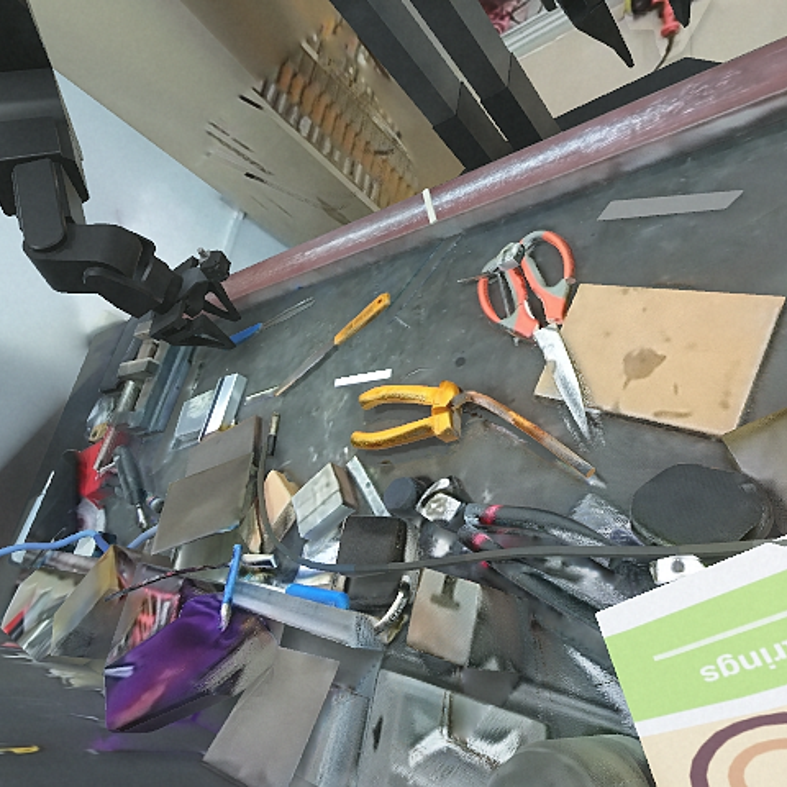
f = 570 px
[request] What depth would a depth sensor at the camera report for the tan rectangular board near x=710, y=338?
Options: 0.385m | 0.749m
[reply] 0.385m
[request] is the small rectangular block near x=471, y=641 thinner than 0.08m across
Options: Yes | No
[reply] Yes
[request] Edge to edge, how wide is the tan rectangular board near x=710, y=338?
Options: 0.068m | 0.129m | 0.244m | 0.462m
[reply] 0.129m
[request] What does the small rectangular block near x=471, y=641 measure lengthwise?
Options: 0.708m | 0.079m | 0.165m | 0.341m
[reply] 0.079m
